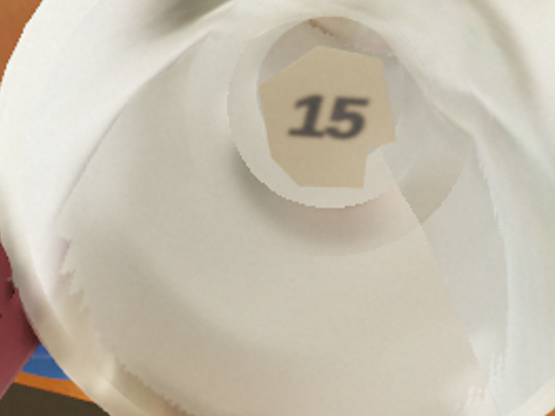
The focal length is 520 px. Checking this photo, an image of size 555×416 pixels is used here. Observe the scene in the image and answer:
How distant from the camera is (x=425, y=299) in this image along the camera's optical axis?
87 mm

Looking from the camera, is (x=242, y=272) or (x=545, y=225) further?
(x=242, y=272)

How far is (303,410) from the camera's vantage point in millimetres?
73

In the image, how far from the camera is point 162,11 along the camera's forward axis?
65 millimetres

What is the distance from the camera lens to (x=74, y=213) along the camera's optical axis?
65 mm

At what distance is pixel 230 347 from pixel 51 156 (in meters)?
0.039

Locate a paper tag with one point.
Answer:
[335,110]

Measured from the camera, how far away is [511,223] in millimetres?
77

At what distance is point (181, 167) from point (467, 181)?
5.6 cm

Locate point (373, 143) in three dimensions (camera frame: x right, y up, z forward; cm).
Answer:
(2.2, 1.4, 11.3)

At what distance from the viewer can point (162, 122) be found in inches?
3.68

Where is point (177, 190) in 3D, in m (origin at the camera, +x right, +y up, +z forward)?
(-0.018, 0.003, 0.098)

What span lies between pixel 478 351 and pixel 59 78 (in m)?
0.061

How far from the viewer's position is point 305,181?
0.118 metres

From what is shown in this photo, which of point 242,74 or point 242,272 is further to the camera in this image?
point 242,74

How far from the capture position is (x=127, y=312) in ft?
0.234

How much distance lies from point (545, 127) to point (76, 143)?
0.059 meters

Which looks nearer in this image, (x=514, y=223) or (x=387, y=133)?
(x=514, y=223)
